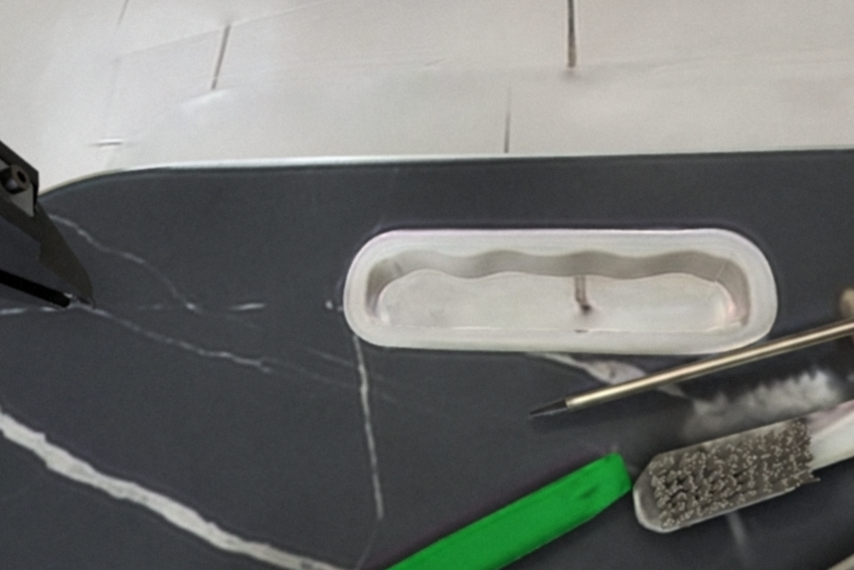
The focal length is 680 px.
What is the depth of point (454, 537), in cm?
15.9
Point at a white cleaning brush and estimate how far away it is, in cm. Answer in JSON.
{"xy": [706, 469], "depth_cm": 15.2}
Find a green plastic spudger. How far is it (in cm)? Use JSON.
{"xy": [518, 522], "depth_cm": 15.8}
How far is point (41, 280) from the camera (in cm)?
15.7
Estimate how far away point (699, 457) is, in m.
0.147
